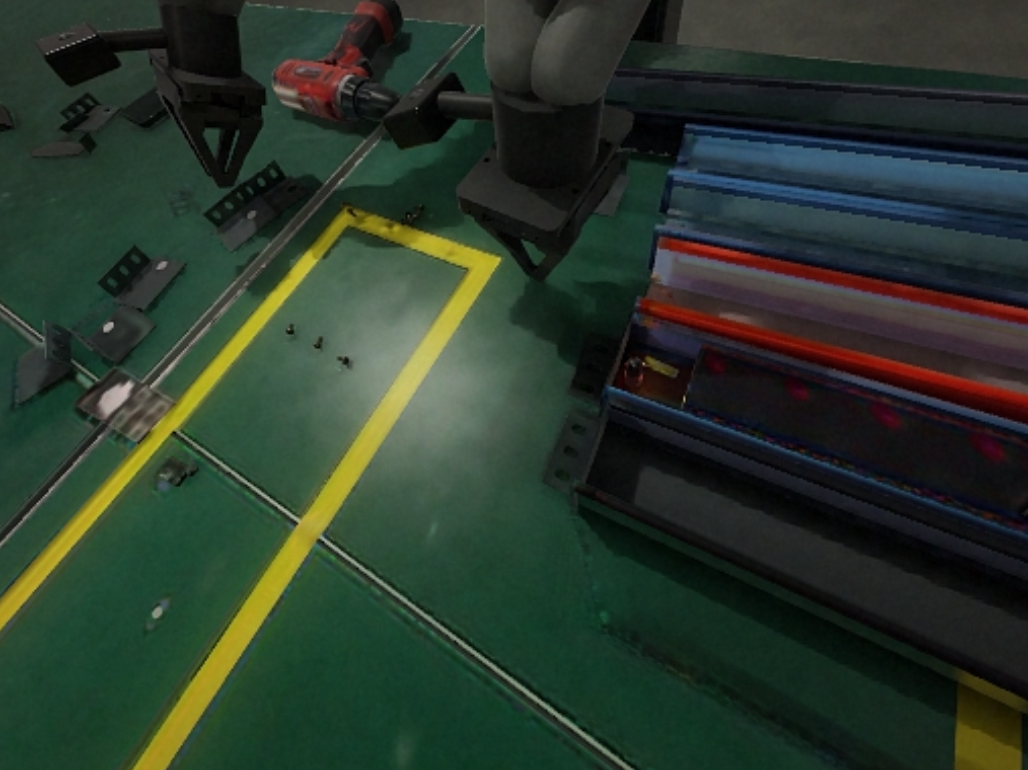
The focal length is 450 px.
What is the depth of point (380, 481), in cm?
32.2
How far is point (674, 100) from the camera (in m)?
0.43
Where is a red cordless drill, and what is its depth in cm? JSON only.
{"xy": [307, 84], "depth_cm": 51.6}
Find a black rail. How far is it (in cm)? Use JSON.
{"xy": [724, 493], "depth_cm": 27.2}
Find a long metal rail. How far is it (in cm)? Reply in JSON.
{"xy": [741, 100], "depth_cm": 40.3}
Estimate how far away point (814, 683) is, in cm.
22.7
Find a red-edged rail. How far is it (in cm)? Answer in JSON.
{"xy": [810, 315], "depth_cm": 31.2}
